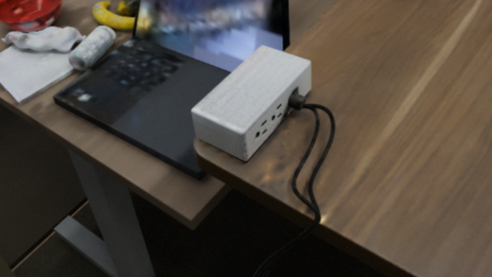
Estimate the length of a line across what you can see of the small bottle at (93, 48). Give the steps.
Physical size ≈ 4.6 cm
Edge pixels: (84, 39), (100, 56)
Size in the image = √((100 − 84)² + (56 − 39)²) = 23 px
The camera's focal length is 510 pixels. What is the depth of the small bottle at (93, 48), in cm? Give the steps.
Distance = focal length × physical size / size in the image = 510 × 4.6 / 23 = 102.0 cm
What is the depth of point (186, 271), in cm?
142.6
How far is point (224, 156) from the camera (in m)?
0.548
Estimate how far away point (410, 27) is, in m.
0.690
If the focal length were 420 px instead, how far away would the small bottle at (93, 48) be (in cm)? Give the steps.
Distance = focal length × physical size / size in the image = 420 × 4.6 / 23 = 84.0 cm
